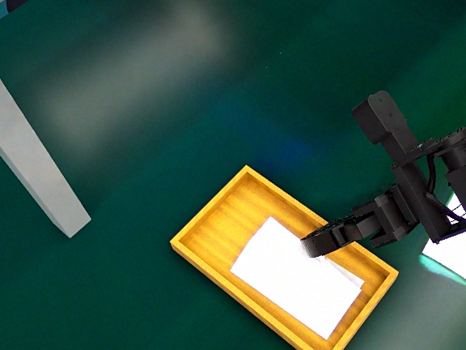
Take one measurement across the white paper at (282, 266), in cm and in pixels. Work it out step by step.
Real span ≈ 15.9 cm
Edge pixels: (248, 242), (346, 311)
Span in pixels = √((346 − 248)² + (311 − 242)²) = 120 px
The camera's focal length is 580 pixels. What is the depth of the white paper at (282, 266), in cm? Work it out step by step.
Depth = focal length × real span ÷ span in pixels = 580 × 15.9 ÷ 120 = 76.8 cm
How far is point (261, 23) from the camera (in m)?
1.05
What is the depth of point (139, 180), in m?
0.87
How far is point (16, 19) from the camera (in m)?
1.05
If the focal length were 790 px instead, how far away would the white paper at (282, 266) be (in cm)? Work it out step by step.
Depth = focal length × real span ÷ span in pixels = 790 × 15.9 ÷ 120 = 104.7 cm
